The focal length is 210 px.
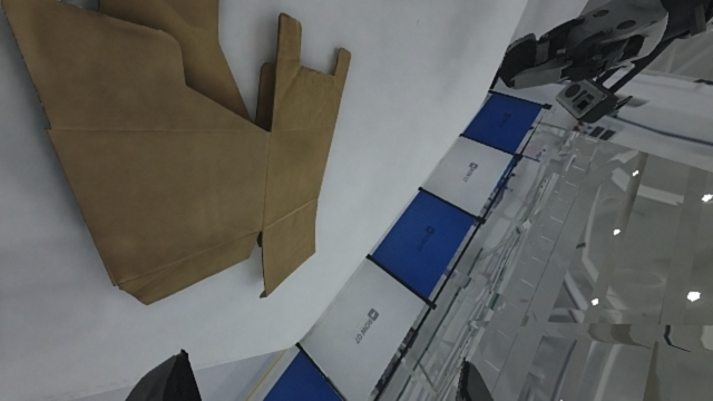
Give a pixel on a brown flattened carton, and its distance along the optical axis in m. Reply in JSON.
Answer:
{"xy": [224, 189], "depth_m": 0.124}

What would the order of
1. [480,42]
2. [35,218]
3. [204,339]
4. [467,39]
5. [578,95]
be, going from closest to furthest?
1. [35,218]
2. [204,339]
3. [578,95]
4. [467,39]
5. [480,42]

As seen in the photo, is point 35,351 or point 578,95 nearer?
point 35,351

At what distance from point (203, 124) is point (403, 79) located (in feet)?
0.774

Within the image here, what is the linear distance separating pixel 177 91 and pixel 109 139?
3.0 cm

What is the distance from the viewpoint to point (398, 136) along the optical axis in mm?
332

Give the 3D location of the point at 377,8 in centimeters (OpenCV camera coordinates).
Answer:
(1.7, -15.7, 16.9)

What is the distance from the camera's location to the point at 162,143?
0.091 meters

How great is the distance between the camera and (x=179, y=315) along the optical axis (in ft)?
0.555

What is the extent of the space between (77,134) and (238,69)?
0.239 feet

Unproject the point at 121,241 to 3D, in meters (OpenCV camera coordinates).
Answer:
(-0.110, 0.019, 0.098)

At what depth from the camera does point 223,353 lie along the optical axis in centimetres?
24.9

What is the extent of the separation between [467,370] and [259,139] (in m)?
0.153

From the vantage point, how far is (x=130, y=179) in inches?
3.51

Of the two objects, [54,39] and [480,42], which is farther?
[480,42]

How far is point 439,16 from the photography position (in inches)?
9.81

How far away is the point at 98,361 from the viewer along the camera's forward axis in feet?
0.445

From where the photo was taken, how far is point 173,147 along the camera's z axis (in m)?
0.095
